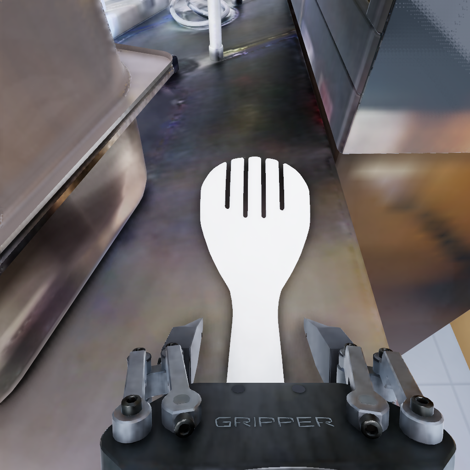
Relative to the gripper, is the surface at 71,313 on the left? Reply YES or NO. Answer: YES
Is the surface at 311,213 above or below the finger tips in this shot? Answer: The surface at 311,213 appears above the finger tips in the shot.
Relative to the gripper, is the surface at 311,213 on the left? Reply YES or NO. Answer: NO
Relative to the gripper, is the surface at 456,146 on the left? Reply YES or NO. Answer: NO
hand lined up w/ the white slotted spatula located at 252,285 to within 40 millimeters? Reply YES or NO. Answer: YES
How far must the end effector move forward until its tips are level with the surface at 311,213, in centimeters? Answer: 7.1 centimeters more.
